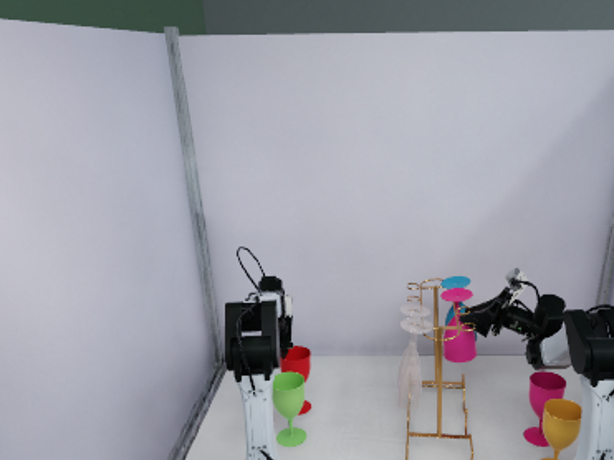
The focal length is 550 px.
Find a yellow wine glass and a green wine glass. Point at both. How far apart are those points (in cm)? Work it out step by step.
Yellow wine glass: pixel (560, 414), depth: about 123.8 cm
Green wine glass: pixel (290, 401), depth: about 127.9 cm
Gap across the image: about 61.7 cm
Depth gap = 127.9 - 123.8 = 4.1 cm
Distance = sqrt(gap across the image^2 + depth gap^2) = sqrt(61.7^2 + 4.1^2) = 61.8 cm
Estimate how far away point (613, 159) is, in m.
1.516
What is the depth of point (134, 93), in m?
1.208
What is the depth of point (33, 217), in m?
0.850
